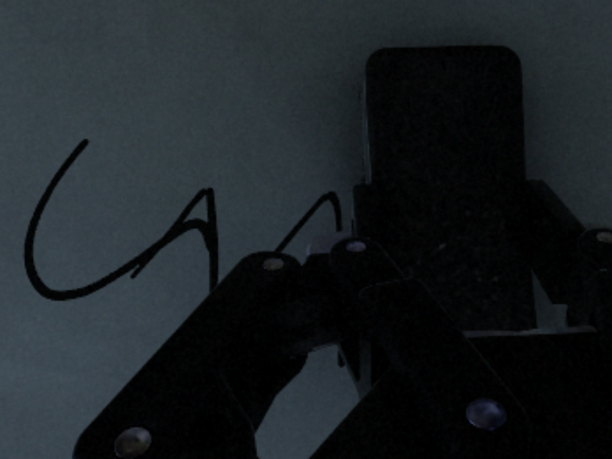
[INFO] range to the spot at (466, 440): 7 centimetres.
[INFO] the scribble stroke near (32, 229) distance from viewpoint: 21 centimetres.
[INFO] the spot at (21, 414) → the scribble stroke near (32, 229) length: 6 centimetres.
